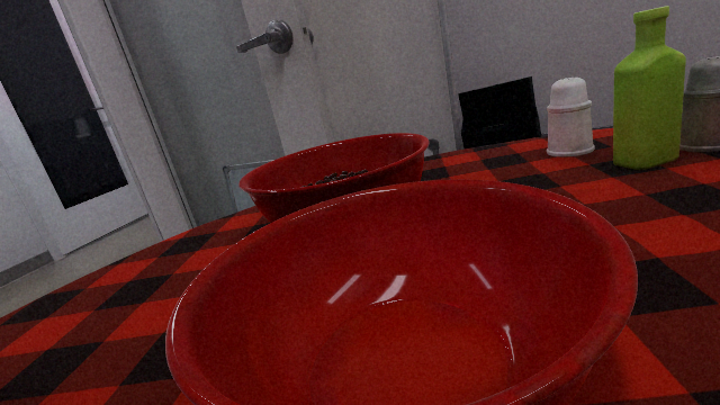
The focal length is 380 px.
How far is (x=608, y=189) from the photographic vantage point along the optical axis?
0.934 feet

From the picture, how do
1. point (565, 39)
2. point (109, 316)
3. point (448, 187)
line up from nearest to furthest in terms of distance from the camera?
point (448, 187)
point (109, 316)
point (565, 39)

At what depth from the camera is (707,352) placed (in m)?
0.139

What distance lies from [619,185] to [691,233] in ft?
0.278

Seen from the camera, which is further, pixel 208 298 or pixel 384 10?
pixel 384 10

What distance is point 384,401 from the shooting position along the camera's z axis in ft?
0.480

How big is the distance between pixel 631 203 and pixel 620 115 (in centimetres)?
8.9

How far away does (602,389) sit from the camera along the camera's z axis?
0.133m

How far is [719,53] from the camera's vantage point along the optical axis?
35.66 inches

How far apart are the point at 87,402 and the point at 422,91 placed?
1158mm

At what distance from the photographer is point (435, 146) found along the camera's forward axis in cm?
121.4

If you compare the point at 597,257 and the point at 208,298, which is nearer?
the point at 597,257

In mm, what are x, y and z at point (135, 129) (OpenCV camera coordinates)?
(-874, -283, 1468)

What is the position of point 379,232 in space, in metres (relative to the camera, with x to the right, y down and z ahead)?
(0.012, 0.017, 0.221)

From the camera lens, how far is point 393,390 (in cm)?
15.0

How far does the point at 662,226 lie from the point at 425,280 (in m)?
0.146

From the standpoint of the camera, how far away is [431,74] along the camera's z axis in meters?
1.169
